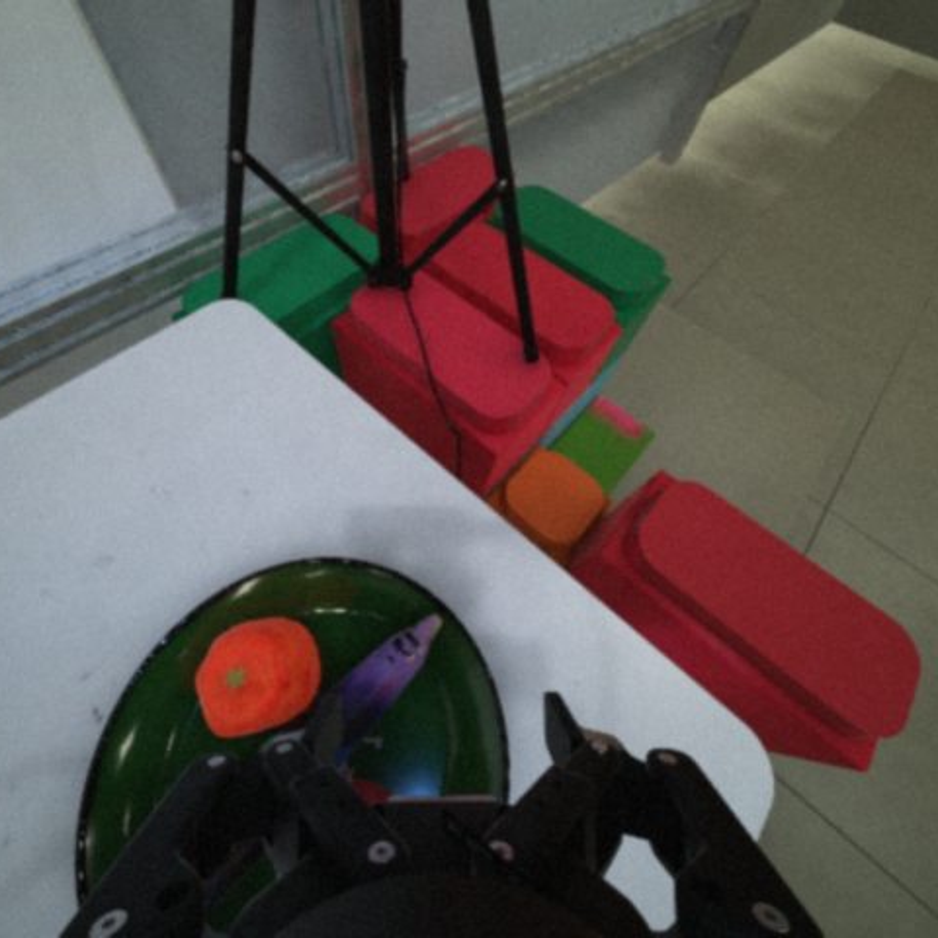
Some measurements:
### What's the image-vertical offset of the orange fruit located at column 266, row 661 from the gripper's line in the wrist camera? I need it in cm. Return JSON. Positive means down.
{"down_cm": -0.5}

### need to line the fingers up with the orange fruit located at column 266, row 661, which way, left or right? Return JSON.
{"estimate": "left"}

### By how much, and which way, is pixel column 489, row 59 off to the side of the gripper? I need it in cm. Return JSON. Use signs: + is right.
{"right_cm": 3.4}

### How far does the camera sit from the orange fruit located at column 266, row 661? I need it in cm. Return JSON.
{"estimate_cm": 22.2}

